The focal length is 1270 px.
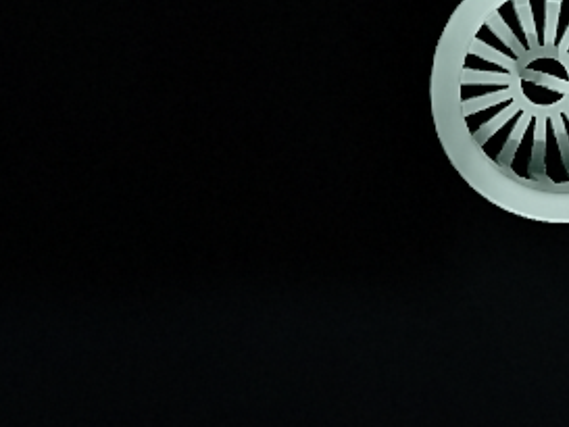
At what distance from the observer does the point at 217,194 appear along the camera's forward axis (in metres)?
0.215

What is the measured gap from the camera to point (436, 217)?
8.54 inches

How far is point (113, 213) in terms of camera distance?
8.48 inches

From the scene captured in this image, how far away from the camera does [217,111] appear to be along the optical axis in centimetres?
21.3

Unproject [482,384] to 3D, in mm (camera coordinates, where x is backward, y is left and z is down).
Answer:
(-222, -34, 29)

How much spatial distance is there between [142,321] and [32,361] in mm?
21

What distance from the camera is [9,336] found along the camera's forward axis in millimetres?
218

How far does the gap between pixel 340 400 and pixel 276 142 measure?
4.7cm

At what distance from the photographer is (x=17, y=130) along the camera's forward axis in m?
0.213

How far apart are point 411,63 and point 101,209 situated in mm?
58

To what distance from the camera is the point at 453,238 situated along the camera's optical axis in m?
0.218

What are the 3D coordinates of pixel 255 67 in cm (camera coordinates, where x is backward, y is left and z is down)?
(-21.2, 0.5, -2.4)

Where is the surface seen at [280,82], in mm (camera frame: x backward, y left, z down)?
(-212, 1, -22)

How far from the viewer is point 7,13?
209mm

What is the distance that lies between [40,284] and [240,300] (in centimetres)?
3.5

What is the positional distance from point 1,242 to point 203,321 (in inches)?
1.47

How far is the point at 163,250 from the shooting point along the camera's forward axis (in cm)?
21.7
